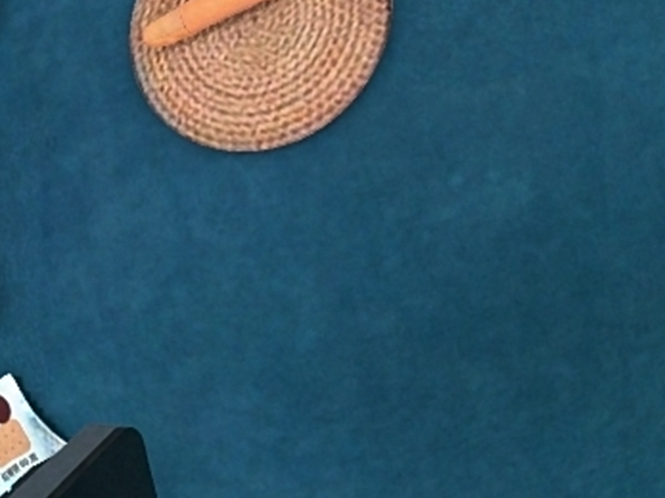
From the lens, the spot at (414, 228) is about 328 millimetres away.
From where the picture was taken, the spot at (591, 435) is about 333 millimetres away.
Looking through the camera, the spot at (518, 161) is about 316 millimetres away.
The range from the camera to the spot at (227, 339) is 350 millimetres.
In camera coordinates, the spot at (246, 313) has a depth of 346 millimetres.
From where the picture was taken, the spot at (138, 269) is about 351 millimetres away.
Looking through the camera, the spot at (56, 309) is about 363 millimetres away.
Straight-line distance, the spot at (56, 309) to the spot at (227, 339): 130 millimetres.
